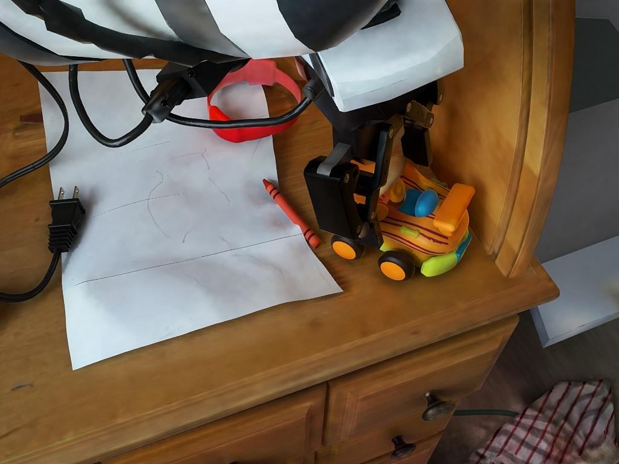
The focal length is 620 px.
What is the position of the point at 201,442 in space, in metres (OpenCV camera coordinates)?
(-0.082, 0.160, 0.469)

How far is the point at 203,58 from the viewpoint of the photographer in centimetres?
22.8

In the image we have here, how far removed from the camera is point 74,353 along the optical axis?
44.8 centimetres

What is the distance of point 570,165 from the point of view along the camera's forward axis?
4.134 ft

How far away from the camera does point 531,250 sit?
0.480 meters

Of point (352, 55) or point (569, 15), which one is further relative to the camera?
point (569, 15)

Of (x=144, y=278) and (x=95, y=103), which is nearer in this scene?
(x=144, y=278)

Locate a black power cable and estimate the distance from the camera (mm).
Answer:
[61, 213], 506 mm

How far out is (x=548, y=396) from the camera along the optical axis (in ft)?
3.887

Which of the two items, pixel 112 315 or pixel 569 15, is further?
pixel 112 315

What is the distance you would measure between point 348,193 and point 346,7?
7.07 inches

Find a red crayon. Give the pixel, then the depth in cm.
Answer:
[271,186], 53.8 cm

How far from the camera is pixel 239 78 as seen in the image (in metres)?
0.602

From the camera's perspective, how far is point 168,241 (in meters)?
0.505

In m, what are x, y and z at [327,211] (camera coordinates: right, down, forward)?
(0.012, -0.013, 0.394)

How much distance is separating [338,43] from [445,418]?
0.585 metres

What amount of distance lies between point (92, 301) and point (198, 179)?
142mm

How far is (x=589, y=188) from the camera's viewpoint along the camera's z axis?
4.314ft

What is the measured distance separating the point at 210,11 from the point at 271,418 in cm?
35.4
